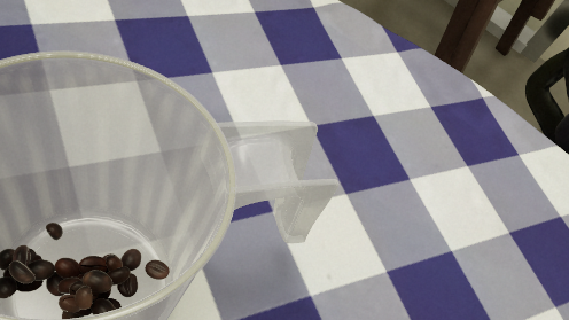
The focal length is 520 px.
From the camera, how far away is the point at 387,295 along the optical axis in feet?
0.77

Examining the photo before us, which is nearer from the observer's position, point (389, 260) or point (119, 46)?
point (389, 260)

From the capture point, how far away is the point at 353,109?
0.970 feet

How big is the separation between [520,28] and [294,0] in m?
1.46

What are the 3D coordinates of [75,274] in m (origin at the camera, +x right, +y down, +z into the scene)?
(-0.078, 0.043, 0.195)

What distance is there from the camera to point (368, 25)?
13.36 inches

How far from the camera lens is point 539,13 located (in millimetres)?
1525

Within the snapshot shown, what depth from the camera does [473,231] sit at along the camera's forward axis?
269 millimetres

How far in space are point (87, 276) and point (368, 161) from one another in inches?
6.04

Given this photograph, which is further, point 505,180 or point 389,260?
point 505,180

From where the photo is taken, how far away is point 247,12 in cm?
31.8

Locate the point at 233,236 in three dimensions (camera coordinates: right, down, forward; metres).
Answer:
(-0.023, 0.034, 0.232)

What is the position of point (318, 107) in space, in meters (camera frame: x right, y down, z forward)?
(0.019, -0.029, 0.290)

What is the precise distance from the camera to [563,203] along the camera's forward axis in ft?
0.98

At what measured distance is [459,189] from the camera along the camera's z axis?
282 mm

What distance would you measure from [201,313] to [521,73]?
1.65 m

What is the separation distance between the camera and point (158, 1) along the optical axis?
0.995 ft

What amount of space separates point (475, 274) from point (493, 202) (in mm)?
50

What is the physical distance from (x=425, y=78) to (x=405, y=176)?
8.0 centimetres

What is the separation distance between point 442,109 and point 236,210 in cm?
15.0
